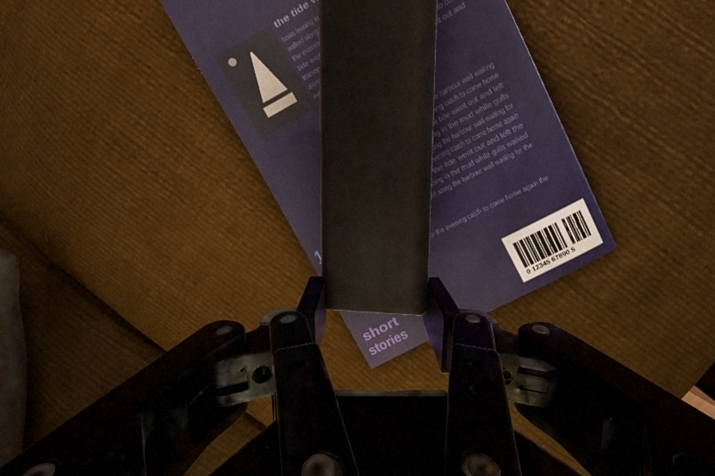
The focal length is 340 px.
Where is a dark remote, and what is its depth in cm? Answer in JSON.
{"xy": [375, 74], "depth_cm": 13.4}
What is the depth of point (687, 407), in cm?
7.1
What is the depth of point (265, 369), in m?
0.104
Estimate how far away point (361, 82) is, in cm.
13.5
